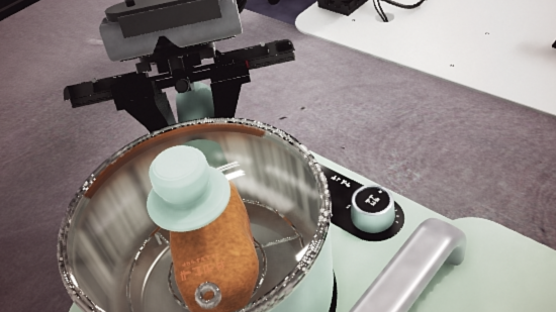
Q: Where along the depth axis is the clear lid at (205, 202), counting from the camera? (in centimetres) Roughly is fine. Just the number.
A: 32
Q: 180cm — is the spot at pixel (54, 24) closer than that to the camera? Reply YES or NO.
A: YES
Q: Distance of the spot at pixel (484, 209) from the lens? (in centimetres) Roughly is fine. Just the number.
A: 50
Q: The spot at pixel (264, 119) is how far from the camera? (in centimetres) Roughly is fine. Just the number.
A: 63
Q: What distance separates the spot at pixel (34, 276) from the camera? (in centimetres) Roughly is fine. Just the number.
A: 51
Q: The spot at pixel (547, 254) and the spot at pixel (493, 162): which is further from the camera?
A: spot at pixel (493, 162)
Q: How far off is the spot at pixel (508, 217) from whoever took this picture? (in centimetres) Roughly is fine. Just the number.
A: 49
